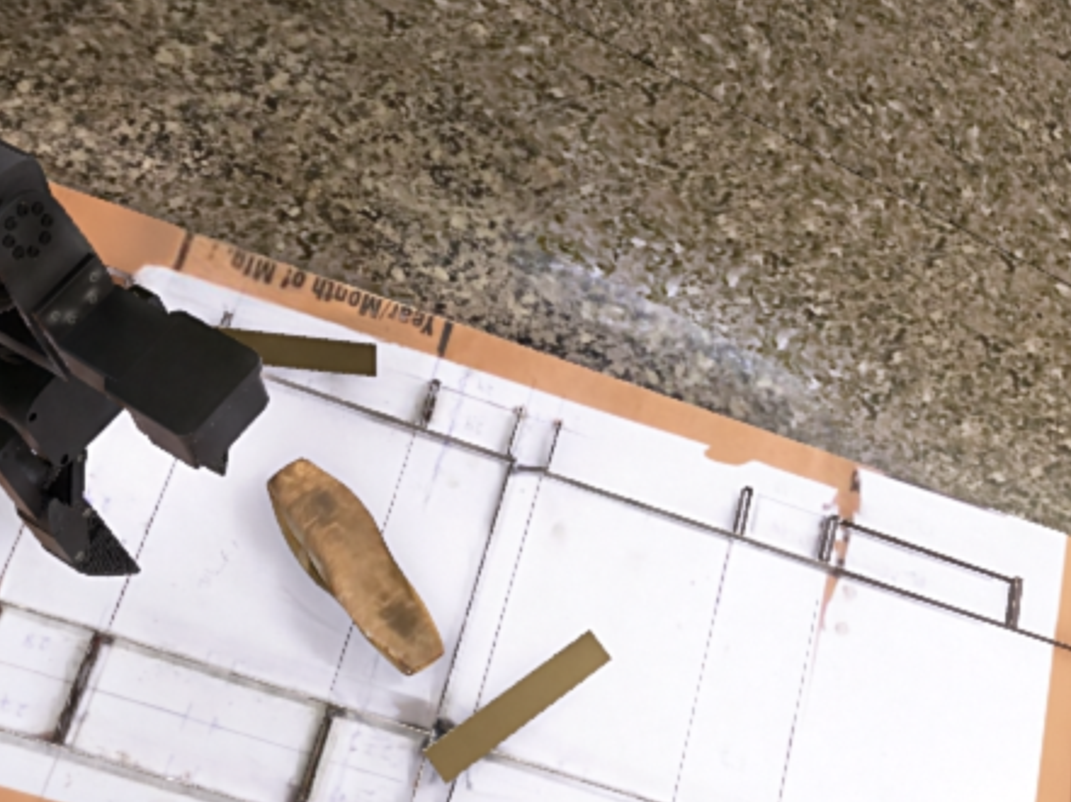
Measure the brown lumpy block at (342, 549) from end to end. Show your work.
Physical size ≈ 14.6 cm
Edges: (286, 465), (423, 670)
Size in pixels = √((423 − 286)² + (670 − 465)²) = 247 px
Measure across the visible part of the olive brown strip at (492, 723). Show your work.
Physical size ≈ 13.0 cm
Edges: (434, 767), (599, 643)
Size in pixels = √((599 − 434)² + (767 − 643)²) = 206 px
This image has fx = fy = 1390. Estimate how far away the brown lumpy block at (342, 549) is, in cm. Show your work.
Distance from the camera = focal length × physical size ÷ size in pixels = 1390 × 14.6 ÷ 247 = 82.2 cm
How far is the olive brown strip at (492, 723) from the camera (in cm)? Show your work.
Distance from the camera = focal length × physical size ÷ size in pixels = 1390 × 13.0 ÷ 206 = 87.7 cm
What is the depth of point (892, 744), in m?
0.90
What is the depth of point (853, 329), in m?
1.02
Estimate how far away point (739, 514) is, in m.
0.92
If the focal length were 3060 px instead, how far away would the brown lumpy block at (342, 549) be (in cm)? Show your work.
Distance from the camera = focal length × physical size ÷ size in pixels = 3060 × 14.6 ÷ 247 = 180.9 cm
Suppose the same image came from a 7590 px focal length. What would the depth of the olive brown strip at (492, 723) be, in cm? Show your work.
Distance from the camera = focal length × physical size ÷ size in pixels = 7590 × 13.0 ÷ 206 = 479.0 cm
